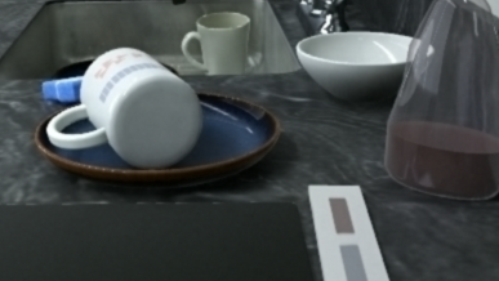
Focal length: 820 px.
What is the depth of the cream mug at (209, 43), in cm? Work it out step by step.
Physical span ≈ 11.1 cm
Endpoints: (181, 43), (247, 43)
Apparent span = 247 − 181 = 66 px
Distance = focal length × physical span / apparent span = 820 × 11.1 / 66 = 137.9 cm
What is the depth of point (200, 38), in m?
1.39
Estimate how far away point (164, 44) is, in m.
1.50
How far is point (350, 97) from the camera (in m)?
0.86
